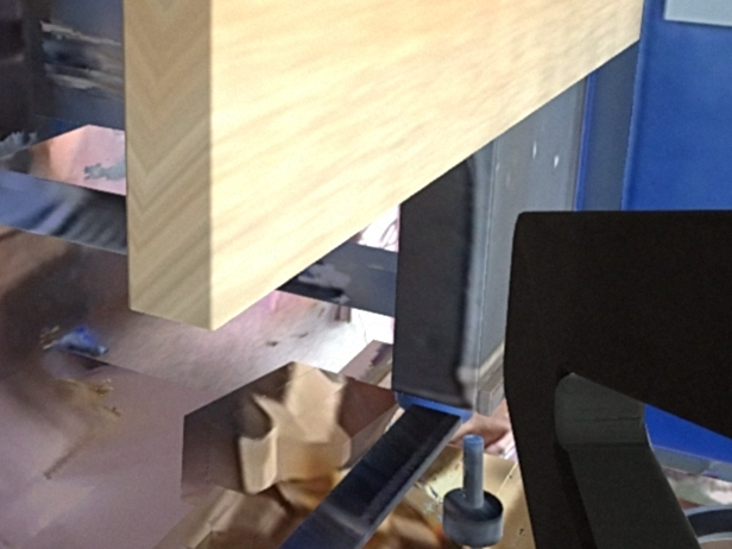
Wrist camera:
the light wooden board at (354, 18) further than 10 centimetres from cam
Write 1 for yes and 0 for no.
1
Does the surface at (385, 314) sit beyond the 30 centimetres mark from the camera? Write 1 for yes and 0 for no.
1
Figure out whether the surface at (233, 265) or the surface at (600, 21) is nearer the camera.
surface at (233, 265)
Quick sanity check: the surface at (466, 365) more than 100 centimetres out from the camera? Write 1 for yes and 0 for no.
0
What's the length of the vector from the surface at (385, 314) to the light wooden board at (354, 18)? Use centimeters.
47.5
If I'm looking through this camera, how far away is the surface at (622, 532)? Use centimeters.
7.2
